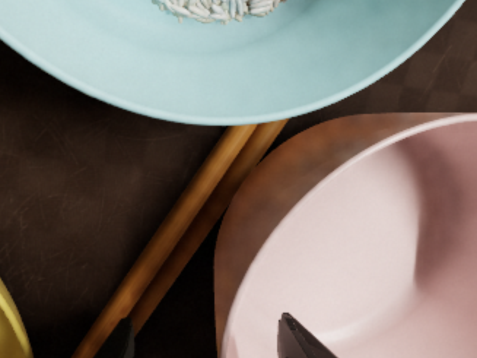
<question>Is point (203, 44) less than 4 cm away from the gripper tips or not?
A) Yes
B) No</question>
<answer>B</answer>
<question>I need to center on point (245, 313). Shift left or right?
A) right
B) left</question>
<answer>A</answer>
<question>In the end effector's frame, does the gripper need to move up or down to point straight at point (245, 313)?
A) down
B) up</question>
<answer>A</answer>
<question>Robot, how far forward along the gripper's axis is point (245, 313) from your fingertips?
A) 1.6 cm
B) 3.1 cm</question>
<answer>B</answer>
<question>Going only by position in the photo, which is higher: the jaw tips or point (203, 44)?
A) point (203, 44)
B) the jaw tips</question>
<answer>A</answer>
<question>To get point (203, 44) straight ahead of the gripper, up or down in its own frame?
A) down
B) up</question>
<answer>B</answer>
